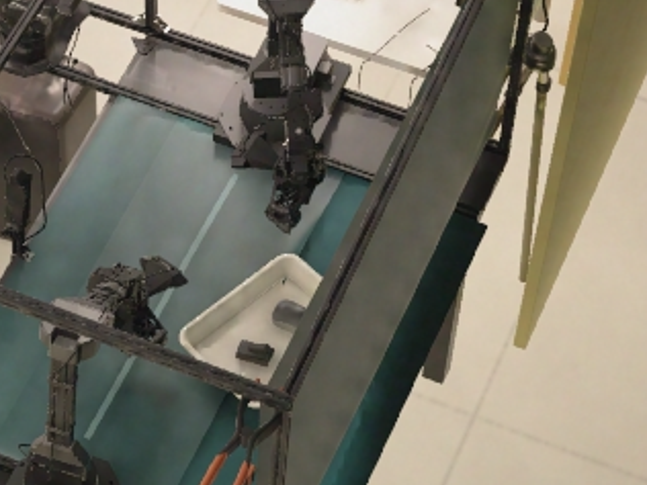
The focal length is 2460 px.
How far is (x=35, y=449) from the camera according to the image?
4.104 m

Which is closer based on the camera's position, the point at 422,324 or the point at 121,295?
the point at 121,295

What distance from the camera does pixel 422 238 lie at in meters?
4.330

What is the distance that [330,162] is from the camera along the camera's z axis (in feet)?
15.504

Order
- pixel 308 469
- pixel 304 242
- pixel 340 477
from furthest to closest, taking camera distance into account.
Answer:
pixel 304 242 > pixel 340 477 > pixel 308 469

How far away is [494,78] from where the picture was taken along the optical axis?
448.3cm

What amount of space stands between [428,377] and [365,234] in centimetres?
175.9

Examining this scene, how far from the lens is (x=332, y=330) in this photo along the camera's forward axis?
3.793 metres

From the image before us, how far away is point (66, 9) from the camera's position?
12.729 ft

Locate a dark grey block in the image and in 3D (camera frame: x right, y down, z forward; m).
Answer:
(267, 353), at (-0.102, 0.200, 4.441)

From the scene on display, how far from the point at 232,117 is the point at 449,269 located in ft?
1.711

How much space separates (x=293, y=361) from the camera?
140.78 inches

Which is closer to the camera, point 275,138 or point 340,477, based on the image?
point 340,477

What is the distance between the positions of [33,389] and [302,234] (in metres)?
0.599

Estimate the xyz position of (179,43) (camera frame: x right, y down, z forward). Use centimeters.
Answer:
(-28.7, -39.5, 489.9)

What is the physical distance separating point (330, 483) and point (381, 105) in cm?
85.5

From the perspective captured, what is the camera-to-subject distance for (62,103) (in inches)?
201.48

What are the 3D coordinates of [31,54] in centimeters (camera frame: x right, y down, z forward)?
(-56.8, -36.7, 479.7)
